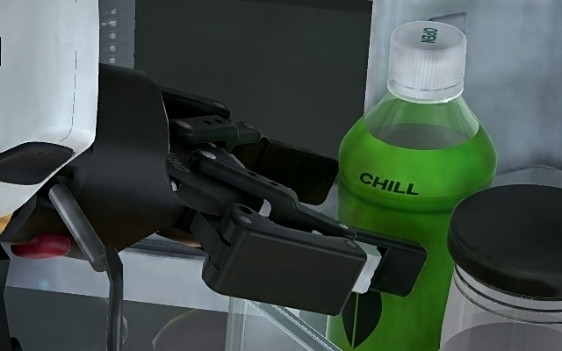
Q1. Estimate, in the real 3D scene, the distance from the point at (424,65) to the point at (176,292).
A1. 556mm.

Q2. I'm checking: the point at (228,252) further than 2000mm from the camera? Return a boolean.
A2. False

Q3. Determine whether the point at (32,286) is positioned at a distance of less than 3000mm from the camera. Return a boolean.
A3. True

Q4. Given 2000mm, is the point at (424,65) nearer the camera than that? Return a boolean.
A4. True

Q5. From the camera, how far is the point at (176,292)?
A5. 1401mm.

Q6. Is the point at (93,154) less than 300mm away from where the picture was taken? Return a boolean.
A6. False

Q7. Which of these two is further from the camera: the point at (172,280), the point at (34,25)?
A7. The point at (172,280).

